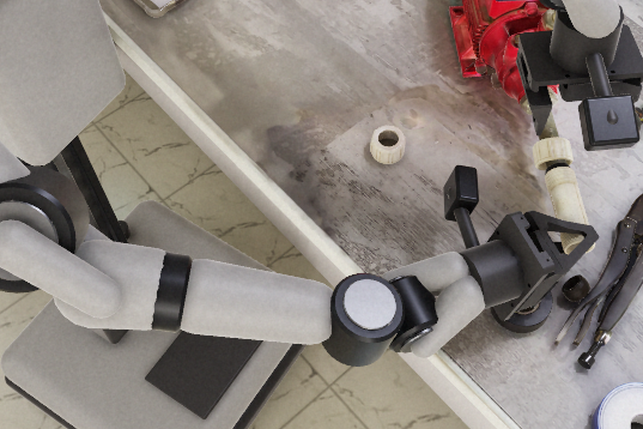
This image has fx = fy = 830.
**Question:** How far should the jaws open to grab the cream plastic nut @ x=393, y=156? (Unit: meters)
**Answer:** 0.038 metres

